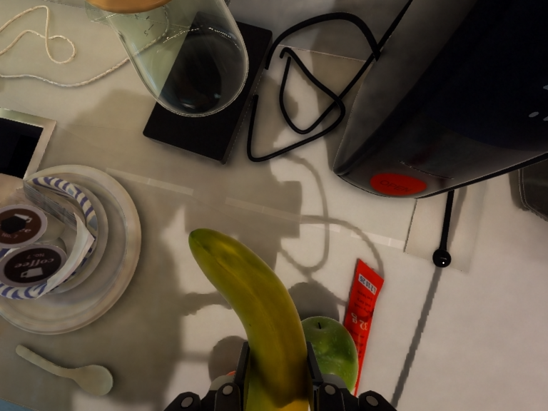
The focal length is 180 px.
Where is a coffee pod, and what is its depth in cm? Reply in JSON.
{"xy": [19, 231], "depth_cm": 20.2}
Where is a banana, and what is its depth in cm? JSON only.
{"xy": [274, 340], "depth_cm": 10.7}
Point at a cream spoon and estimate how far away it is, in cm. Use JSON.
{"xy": [95, 385], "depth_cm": 23.1}
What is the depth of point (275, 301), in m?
0.115
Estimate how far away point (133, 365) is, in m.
0.236
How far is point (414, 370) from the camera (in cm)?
22.4
